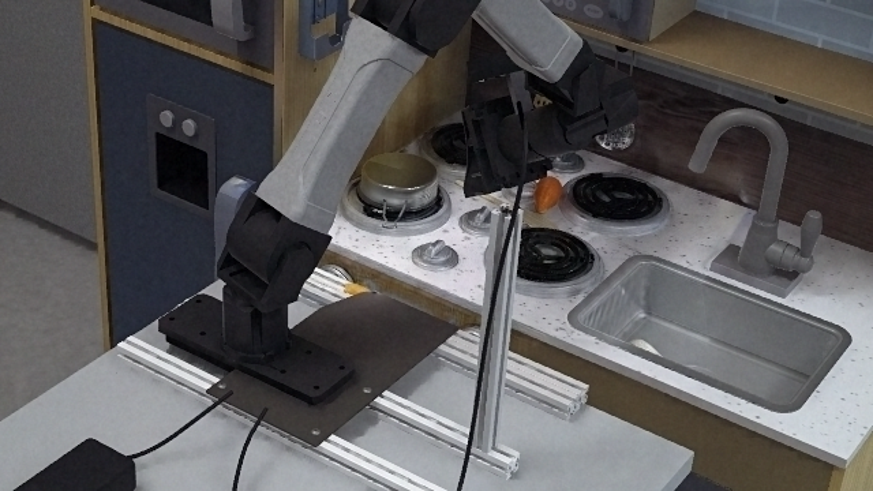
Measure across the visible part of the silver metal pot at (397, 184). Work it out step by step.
Actual size ≈ 9.2 cm
Edges: (367, 203), (430, 162)
Apparent size = √((430 − 367)² + (203 − 162)²) = 75 px
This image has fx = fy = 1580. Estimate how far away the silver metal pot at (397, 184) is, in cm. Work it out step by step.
Distance = focal length × actual size / apparent size = 1580 × 9.2 / 75 = 193.8 cm
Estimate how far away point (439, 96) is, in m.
2.033
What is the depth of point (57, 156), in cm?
277.2
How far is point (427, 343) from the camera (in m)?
1.582
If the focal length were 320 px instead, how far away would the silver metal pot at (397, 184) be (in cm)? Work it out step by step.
Distance = focal length × actual size / apparent size = 320 × 9.2 / 75 = 39.3 cm
